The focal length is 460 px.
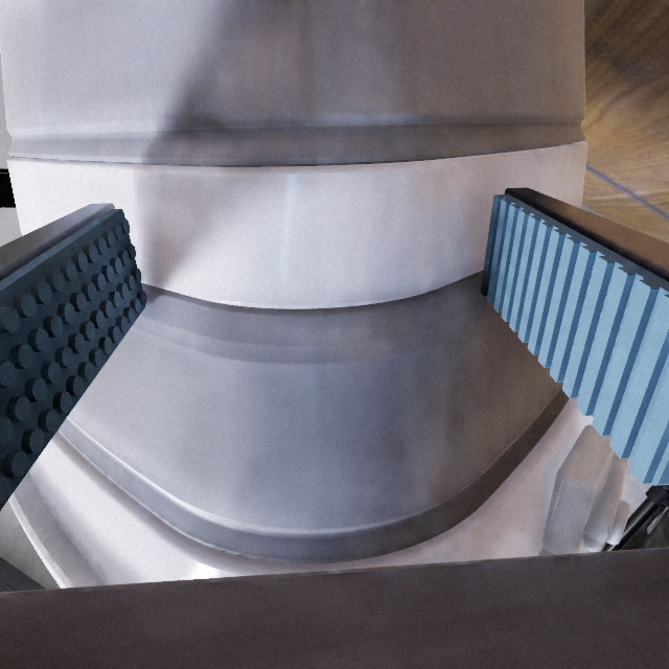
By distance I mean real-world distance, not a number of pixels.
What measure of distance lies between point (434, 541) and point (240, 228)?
8.0 cm

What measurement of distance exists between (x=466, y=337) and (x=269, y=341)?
0.144 ft

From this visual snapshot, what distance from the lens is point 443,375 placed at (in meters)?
0.098

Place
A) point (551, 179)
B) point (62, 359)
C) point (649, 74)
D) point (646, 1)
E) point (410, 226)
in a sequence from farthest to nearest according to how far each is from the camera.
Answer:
1. point (649, 74)
2. point (646, 1)
3. point (551, 179)
4. point (410, 226)
5. point (62, 359)

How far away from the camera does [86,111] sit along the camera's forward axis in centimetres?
10.5

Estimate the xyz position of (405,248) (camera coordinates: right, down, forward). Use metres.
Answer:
(0.014, -0.017, 0.088)

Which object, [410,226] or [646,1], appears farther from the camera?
[646,1]

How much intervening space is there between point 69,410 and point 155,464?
0.150ft

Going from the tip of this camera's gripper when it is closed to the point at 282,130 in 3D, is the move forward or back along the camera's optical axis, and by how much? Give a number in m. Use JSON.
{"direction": "back", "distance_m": 0.027}

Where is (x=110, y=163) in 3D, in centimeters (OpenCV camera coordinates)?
(-5.0, -3.8, 10.3)

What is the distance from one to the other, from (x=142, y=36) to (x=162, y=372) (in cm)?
6.7

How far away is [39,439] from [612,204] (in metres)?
0.745

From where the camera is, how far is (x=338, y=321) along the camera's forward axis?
8.8 centimetres

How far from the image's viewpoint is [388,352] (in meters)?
0.090

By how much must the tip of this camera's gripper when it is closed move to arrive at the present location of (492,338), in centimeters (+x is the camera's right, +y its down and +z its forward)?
(4.2, 2.3, 0.3)

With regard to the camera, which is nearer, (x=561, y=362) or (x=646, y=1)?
(x=561, y=362)

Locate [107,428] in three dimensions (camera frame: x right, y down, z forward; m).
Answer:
(-0.060, 0.025, 0.121)

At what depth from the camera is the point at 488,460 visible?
0.372 ft

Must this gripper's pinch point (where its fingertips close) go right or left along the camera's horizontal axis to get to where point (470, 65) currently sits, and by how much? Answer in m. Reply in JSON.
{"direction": "right", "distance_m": 0.032}

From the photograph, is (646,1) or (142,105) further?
(646,1)

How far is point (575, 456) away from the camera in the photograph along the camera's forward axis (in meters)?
0.138

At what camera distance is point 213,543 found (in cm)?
10.2

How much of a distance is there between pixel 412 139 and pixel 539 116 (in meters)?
0.056

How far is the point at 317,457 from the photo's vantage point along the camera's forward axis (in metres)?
0.092

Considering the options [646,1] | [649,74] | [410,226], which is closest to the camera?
[410,226]

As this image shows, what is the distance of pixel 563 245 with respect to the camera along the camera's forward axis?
2.74 inches

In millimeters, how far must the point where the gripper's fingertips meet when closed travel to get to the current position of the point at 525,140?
59
